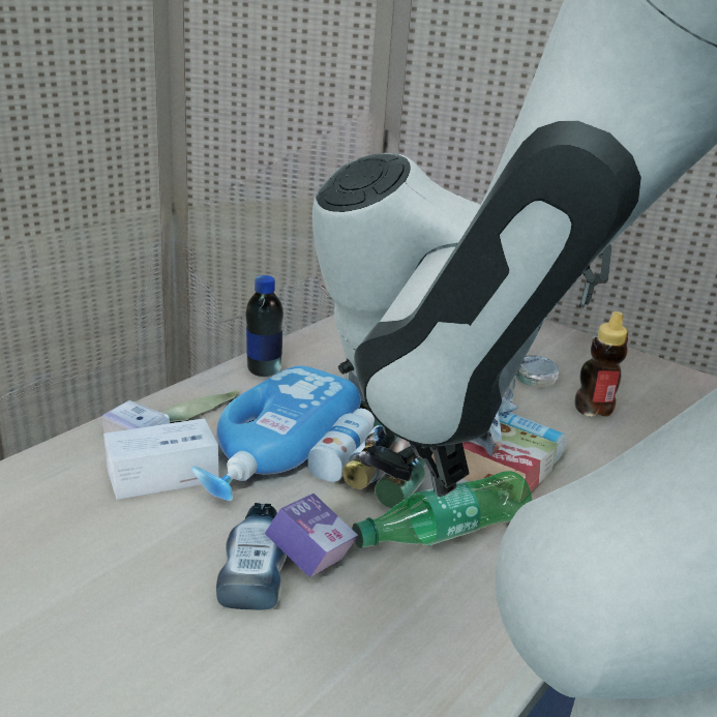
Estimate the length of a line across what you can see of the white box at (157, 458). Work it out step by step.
Real size ≈ 13.1 cm
Edge pixels: (107, 466), (218, 449)
Size in pixels = √((218 − 107)² + (466 − 449)²) = 112 px
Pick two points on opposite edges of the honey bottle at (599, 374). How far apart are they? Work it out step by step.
Real size ≈ 5.8 cm
Edge pixels: (580, 371), (620, 379)
Size in pixels = √((620 − 580)² + (379 − 371)²) = 41 px
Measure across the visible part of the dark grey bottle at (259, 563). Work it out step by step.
Real size ≈ 5.8 cm
Edge pixels: (226, 558), (281, 567)
Size in pixels = √((281 − 226)² + (567 − 558)²) = 56 px
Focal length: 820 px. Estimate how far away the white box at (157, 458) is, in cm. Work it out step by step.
Distance from the camera = focal length × real size / size in pixels = 820 × 13.1 / 112 = 95.9 cm
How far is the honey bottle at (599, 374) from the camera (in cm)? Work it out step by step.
Distance from the camera = focal length × real size / size in pixels = 820 × 5.8 / 41 = 116.0 cm
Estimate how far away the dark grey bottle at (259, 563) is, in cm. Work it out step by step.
Distance from the camera = focal length × real size / size in pixels = 820 × 5.8 / 56 = 84.9 cm
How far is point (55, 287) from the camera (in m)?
1.758
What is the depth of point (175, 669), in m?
0.767
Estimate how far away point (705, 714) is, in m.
0.449
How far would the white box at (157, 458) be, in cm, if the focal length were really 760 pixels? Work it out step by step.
Distance from the camera = focal length × real size / size in pixels = 760 × 13.1 / 112 = 88.9 cm
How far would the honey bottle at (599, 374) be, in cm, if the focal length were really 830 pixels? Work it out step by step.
Distance from the camera = focal length × real size / size in pixels = 830 × 5.8 / 41 = 117.4 cm
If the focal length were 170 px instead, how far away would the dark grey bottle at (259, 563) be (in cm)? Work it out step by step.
Distance from the camera = focal length × real size / size in pixels = 170 × 5.8 / 56 = 17.6 cm
